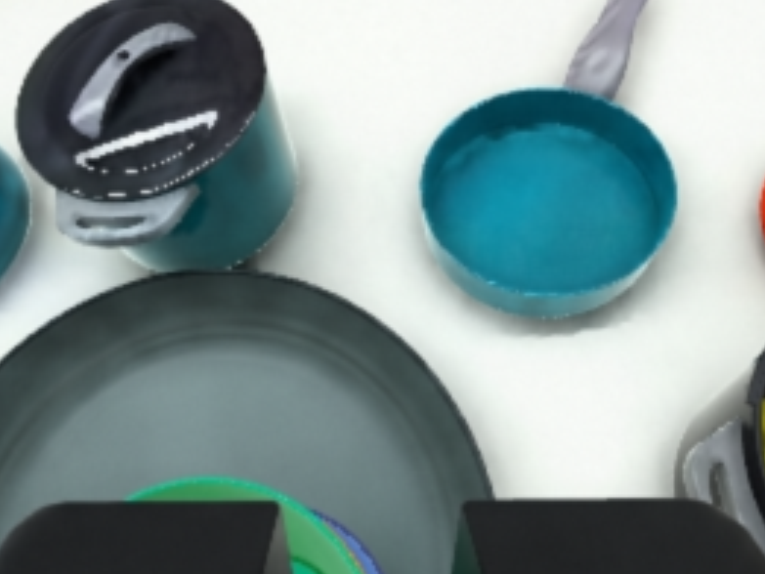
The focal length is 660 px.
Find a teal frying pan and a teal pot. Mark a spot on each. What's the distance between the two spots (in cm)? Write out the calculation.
Teal frying pan: at (534, 171), depth ≈ 33.3 cm
Teal pot: at (218, 197), depth ≈ 28.4 cm
Difference in the image plane ≈ 15.2 cm
Depth difference = 33.3 − 28.4 = 4.9 cm
Distance = √(difference in the image plane² + depth difference²) = √(15.2² + 4.9²) = 16.0 cm
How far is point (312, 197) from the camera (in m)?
0.350
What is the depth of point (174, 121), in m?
0.268
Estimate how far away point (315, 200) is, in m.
0.349
